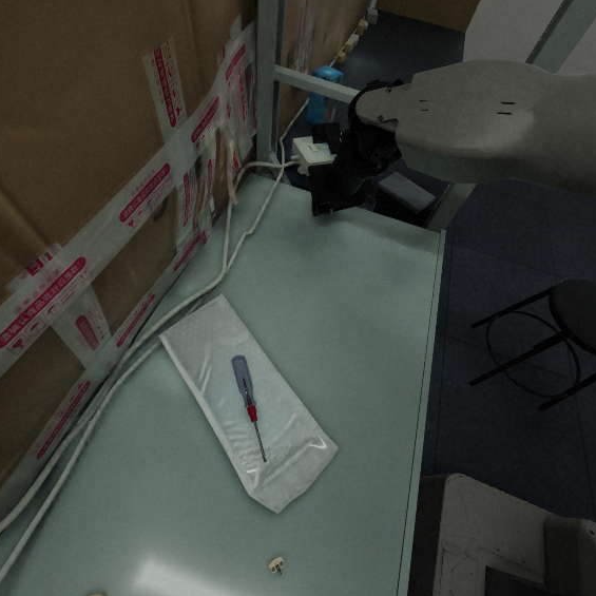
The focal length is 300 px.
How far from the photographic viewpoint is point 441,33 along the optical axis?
1.256m

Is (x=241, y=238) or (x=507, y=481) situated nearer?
(x=241, y=238)

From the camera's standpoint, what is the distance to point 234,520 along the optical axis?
319 mm

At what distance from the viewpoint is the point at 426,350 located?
1.518 ft

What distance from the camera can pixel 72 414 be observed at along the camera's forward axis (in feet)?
1.113

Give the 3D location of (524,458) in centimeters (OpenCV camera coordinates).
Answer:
(86.9, 61.9, 114.4)

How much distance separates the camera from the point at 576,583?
670 millimetres

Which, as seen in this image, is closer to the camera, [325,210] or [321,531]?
[321,531]

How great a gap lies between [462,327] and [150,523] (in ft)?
4.837

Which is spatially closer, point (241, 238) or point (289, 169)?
point (241, 238)

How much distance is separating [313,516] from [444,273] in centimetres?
154.1

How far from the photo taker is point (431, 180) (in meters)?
0.704

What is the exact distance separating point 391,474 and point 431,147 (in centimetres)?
37.4

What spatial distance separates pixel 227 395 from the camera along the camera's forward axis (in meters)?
0.376

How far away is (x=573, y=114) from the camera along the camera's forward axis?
266 mm

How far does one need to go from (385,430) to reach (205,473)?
8.98 inches

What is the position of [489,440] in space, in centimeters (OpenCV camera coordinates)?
(74.8, 55.9, 116.6)
